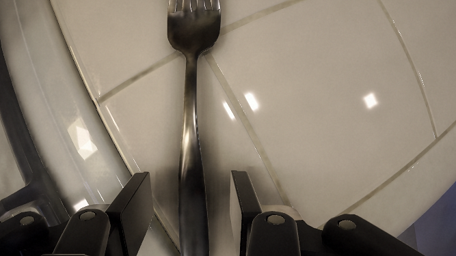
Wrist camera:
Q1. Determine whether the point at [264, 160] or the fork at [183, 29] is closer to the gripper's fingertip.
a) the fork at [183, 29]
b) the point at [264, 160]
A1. b)

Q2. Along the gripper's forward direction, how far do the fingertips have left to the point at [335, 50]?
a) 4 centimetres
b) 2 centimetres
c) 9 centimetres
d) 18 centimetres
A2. b)

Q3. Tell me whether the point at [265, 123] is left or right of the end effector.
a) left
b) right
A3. b)

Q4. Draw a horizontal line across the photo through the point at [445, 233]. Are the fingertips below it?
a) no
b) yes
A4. a)

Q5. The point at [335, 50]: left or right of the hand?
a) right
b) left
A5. a)

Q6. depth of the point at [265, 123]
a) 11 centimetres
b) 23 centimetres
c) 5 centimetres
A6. a)

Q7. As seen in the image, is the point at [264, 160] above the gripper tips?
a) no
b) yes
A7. b)

